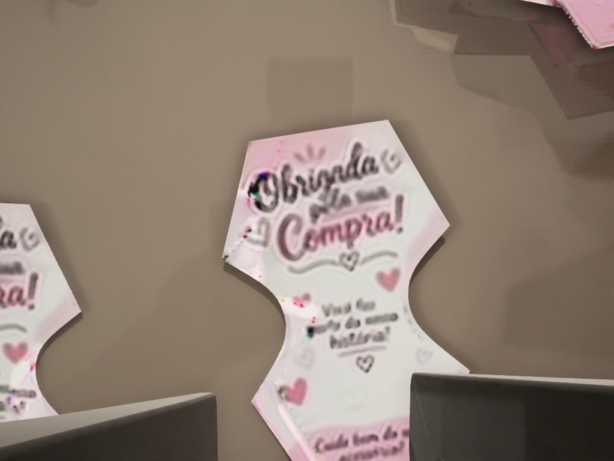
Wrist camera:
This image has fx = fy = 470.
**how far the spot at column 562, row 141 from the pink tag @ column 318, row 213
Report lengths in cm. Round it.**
6

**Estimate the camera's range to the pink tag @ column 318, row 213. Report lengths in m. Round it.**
0.10

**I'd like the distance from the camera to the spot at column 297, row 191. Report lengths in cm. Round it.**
10

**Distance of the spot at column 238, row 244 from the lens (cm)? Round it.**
10

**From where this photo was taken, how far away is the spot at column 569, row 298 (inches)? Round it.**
4

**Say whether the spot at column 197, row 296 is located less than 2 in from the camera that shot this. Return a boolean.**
False

